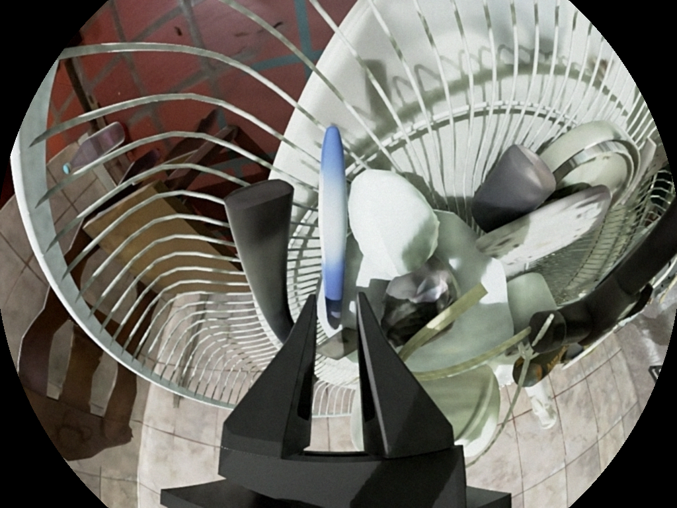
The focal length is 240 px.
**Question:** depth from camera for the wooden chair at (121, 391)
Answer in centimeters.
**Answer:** I'd say 42.1 centimeters.

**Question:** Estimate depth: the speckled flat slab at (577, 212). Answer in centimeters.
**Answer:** About 6.8 centimeters from the camera.

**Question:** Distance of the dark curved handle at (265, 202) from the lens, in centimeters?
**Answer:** It's 5.8 centimeters away.

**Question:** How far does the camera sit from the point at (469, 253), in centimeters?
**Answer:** Close to 11.9 centimeters.

